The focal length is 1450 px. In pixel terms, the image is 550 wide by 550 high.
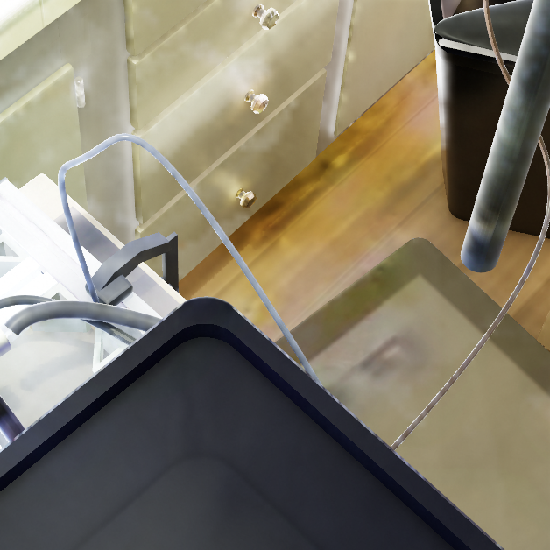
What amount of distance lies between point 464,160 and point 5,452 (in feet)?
4.50

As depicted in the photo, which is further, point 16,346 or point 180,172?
point 180,172

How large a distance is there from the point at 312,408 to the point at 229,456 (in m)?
0.07

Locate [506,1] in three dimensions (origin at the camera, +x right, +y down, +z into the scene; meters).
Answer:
(0.345, -0.407, 2.159)

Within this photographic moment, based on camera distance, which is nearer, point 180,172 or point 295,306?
point 180,172

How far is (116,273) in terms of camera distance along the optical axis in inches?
48.62

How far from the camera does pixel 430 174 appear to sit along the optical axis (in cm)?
251.5

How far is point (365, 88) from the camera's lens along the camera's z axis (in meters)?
2.38

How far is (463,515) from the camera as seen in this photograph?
1.01 m

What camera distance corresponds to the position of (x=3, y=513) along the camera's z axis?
1.00 metres

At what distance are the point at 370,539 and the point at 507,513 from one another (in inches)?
48.62

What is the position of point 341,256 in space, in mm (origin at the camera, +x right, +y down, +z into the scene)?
(110, -31, 2421)

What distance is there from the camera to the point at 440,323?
92.77 inches

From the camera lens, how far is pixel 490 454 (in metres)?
2.24

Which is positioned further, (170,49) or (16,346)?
(170,49)

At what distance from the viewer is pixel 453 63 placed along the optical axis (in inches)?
78.51

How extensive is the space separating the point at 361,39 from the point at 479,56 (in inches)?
12.01
